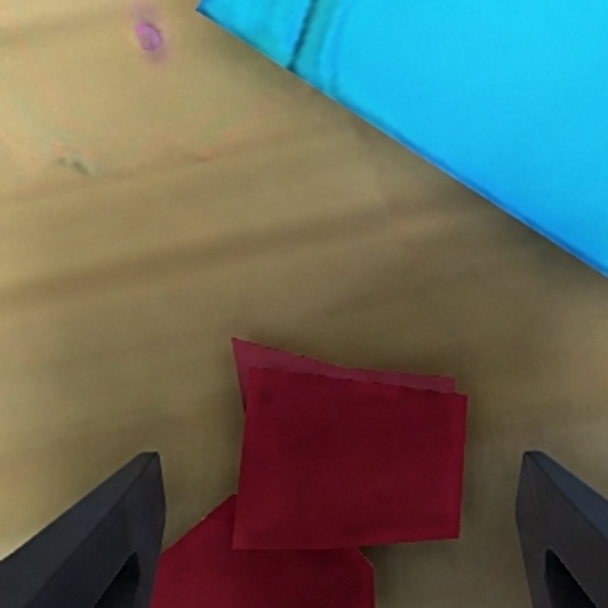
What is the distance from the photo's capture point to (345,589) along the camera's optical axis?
0.421ft

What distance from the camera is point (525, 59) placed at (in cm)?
9.3

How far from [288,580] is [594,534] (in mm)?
68

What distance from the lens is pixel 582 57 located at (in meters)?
0.09

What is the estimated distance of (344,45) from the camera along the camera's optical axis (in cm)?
9.3

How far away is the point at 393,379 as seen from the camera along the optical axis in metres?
0.11

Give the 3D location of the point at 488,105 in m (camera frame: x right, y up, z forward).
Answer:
(0.029, 0.031, 0.095)

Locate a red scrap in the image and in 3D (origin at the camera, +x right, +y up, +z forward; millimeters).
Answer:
[331,496], at (6, -34, 121)

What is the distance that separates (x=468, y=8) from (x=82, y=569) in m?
0.09

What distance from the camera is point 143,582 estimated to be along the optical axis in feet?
0.33

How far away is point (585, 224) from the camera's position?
0.330 feet

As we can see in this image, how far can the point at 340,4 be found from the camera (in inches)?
3.61

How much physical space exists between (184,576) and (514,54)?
4.41 inches

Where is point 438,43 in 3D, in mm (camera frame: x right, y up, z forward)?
(21, 40, 93)
